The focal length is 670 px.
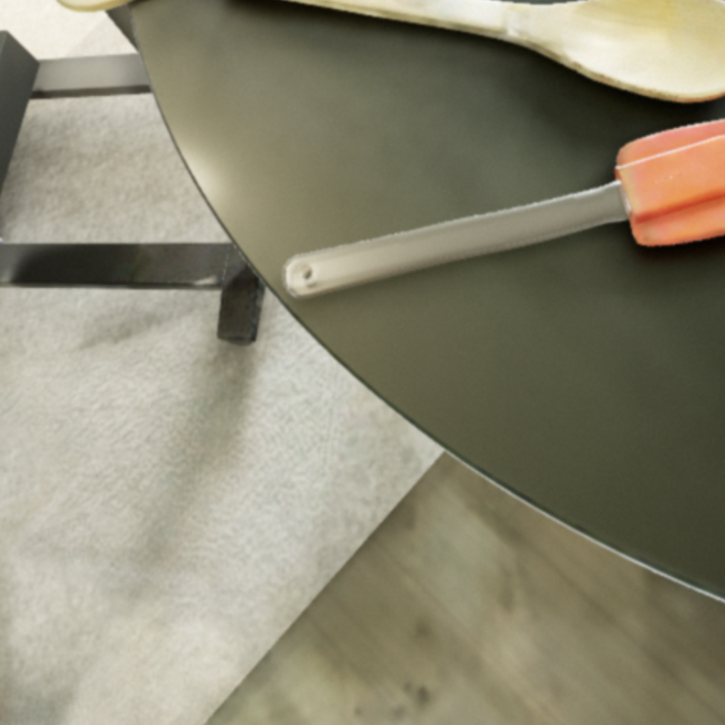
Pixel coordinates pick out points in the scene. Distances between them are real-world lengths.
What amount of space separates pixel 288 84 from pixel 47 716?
1.12 m

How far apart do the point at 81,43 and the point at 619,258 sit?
5.233 feet

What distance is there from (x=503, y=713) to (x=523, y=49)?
0.88 meters

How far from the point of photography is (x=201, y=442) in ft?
3.88

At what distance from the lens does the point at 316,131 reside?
36.2 cm

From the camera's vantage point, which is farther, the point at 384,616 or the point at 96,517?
the point at 96,517

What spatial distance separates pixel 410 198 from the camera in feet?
1.09

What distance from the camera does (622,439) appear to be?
0.27 meters

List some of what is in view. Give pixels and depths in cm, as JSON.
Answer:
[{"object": "wooden spoon", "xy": [606, 34], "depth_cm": 32.4}]

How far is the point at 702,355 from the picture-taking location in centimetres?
27.2

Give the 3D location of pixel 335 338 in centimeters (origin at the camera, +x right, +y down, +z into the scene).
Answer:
(-1.2, -1.1, 32.3)

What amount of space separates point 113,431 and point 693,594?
0.98 m

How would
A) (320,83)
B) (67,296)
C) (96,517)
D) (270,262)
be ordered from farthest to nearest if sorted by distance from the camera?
(67,296), (96,517), (320,83), (270,262)

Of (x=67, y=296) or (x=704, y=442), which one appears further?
(x=67, y=296)

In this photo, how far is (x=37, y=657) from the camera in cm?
115.1

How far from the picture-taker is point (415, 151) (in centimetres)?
34.1

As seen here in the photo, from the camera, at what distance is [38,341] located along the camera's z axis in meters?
1.34

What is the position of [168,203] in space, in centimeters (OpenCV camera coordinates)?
(-37.1, -30.9, 135.6)
